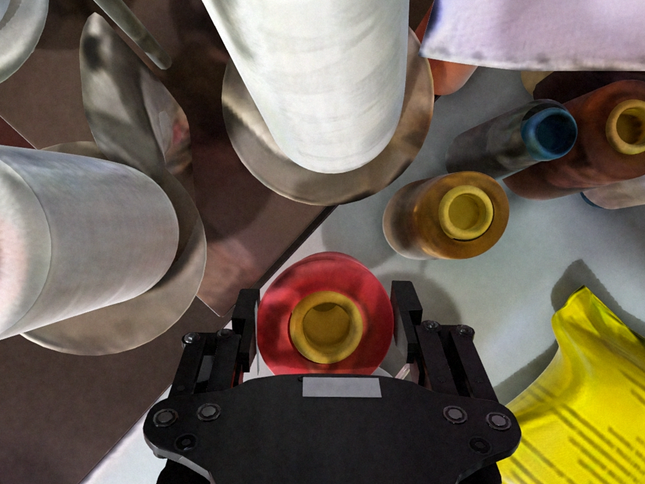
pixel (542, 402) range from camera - 30.9cm.
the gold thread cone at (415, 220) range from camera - 25.0cm.
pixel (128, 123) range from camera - 24.8cm.
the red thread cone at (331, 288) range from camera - 17.4cm.
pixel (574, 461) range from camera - 29.9cm.
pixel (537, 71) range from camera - 32.2cm.
